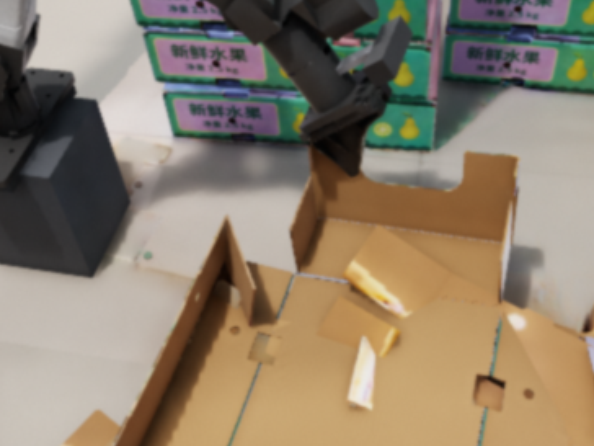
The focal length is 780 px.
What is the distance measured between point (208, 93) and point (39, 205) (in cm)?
31.2

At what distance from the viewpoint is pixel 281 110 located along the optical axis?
3.725 ft

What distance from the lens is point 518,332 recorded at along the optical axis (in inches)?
33.75

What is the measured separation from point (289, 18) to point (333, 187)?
0.769ft

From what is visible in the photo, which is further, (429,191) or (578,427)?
(429,191)

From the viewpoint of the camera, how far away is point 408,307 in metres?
0.890

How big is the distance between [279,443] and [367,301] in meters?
0.198

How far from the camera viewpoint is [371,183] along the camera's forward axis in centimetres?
93.6

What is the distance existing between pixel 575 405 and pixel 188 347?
420 millimetres

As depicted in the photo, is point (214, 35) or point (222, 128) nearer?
point (214, 35)

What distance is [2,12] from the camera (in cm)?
79.5

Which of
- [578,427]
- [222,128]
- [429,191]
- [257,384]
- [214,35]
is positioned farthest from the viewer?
[222,128]

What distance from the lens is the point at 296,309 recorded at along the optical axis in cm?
91.2

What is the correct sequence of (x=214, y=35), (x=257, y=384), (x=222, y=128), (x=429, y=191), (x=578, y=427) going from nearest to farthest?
(x=578, y=427), (x=257, y=384), (x=429, y=191), (x=214, y=35), (x=222, y=128)

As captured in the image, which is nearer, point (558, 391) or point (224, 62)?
point (558, 391)

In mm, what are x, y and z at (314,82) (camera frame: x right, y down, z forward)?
(18, -149, 830)

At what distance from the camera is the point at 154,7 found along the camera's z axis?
3.449 ft

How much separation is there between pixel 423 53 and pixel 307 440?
0.517 meters

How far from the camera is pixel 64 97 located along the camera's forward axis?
0.981 meters

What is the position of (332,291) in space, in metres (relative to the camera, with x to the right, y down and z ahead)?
(0.042, 0.081, 0.923)

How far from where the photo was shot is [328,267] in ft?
3.109

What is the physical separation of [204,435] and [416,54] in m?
0.549

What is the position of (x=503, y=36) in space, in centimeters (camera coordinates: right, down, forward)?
(31.1, -28.0, 117.3)
